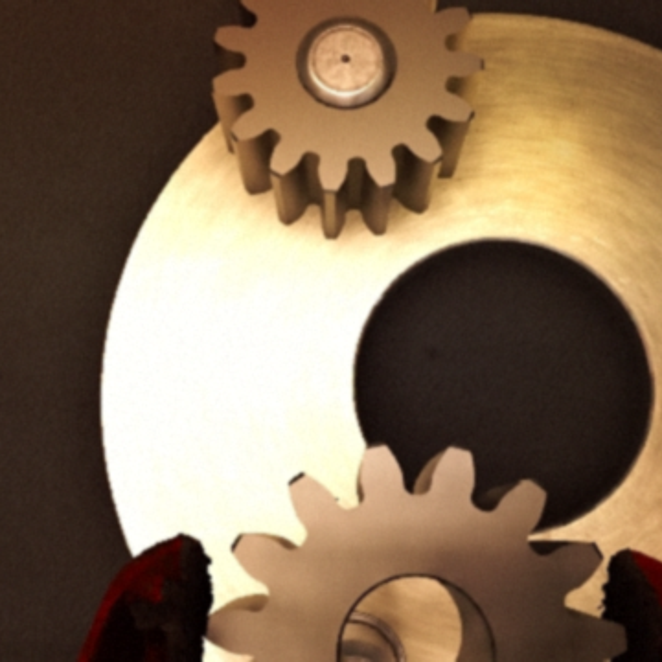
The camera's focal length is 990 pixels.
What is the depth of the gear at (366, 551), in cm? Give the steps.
True size ~ 3.7 cm
Opposite edges: (232, 551), (600, 551)
Size in the image = 600 - 232 = 368 px
Distance = focal length * true size / size in the image = 990 * 3.7 / 368 = 10.0 cm
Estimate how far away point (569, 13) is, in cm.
19.1
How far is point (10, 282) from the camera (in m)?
0.180
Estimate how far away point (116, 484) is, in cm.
16.5
